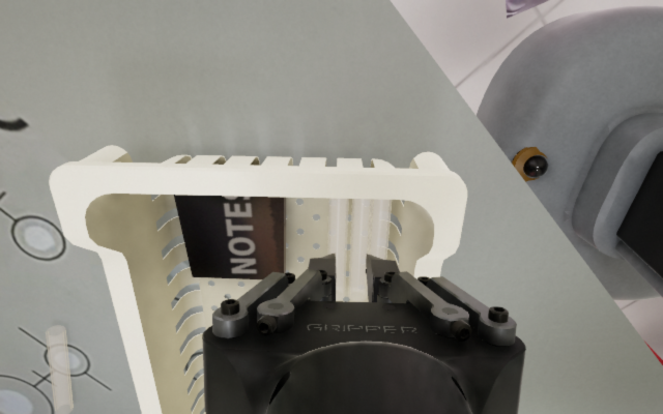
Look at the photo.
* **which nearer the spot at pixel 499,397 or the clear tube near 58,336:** The spot at pixel 499,397.
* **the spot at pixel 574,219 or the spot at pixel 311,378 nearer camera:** The spot at pixel 311,378.
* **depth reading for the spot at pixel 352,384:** 7.6 cm.
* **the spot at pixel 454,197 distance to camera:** 18.0 cm.
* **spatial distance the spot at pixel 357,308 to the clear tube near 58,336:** 28.3 cm.
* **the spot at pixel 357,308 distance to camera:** 13.7 cm.
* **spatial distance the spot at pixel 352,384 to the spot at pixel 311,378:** 1.1 cm.
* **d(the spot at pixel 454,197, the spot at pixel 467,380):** 9.3 cm.
